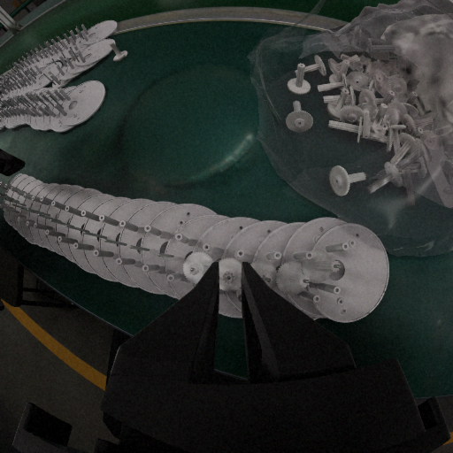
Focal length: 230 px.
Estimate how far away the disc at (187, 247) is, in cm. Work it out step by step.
Physical span ≈ 5.3 cm
Opposite edges: (168, 285), (204, 215)
Span in the image = √((204 - 168)² + (285 - 215)²) = 79 px
Distance from the camera = focal length × physical span / span in the image = 230 × 5.3 / 79 = 15.4 cm
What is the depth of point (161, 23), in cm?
22.0
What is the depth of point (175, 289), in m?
0.146
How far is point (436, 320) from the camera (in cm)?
11.9
